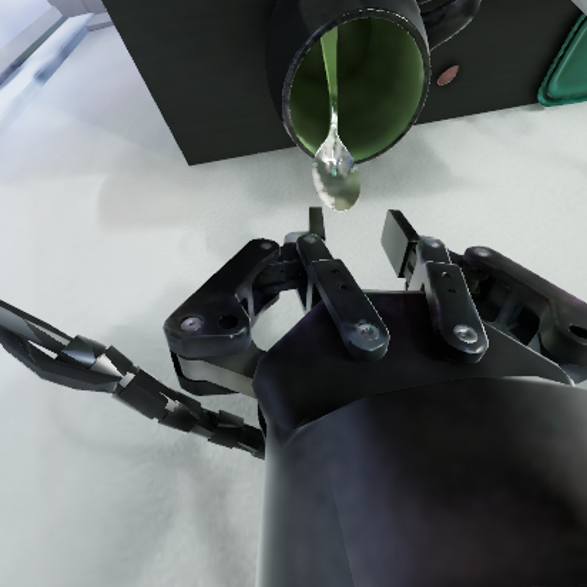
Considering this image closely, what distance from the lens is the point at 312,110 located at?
0.794 feet

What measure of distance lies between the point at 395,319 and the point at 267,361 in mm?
41

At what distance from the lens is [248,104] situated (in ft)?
0.862

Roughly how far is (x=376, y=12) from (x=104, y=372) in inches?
7.41

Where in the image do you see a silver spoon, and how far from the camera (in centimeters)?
(334, 168), 19.8 centimeters

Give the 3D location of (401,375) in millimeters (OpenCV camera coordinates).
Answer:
(27, 20, 73)

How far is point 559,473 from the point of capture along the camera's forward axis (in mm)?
33

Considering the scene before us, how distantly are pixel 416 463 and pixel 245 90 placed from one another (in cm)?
30.3

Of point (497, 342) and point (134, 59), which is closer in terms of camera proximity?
point (497, 342)

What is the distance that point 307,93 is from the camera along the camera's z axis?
0.241m

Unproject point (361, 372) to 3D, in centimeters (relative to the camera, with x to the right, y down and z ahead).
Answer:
(1.7, 1.9, 7.4)

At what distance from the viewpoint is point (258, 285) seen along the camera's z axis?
124mm

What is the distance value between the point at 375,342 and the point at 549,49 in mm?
352

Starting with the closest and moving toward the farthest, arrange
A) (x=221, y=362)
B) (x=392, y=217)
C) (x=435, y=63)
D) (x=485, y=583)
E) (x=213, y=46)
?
(x=485, y=583), (x=221, y=362), (x=392, y=217), (x=213, y=46), (x=435, y=63)

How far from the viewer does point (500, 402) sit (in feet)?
0.131

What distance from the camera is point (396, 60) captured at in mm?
208

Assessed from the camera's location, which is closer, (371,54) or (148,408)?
(148,408)

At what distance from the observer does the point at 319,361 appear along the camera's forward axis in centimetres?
7.6
